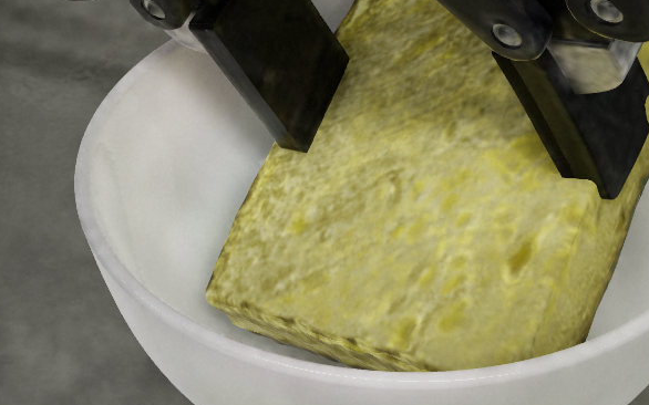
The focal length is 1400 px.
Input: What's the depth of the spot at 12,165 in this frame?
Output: 33.1 centimeters.
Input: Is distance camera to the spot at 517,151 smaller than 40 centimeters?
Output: Yes.
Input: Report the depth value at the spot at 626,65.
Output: 20.1 centimeters.
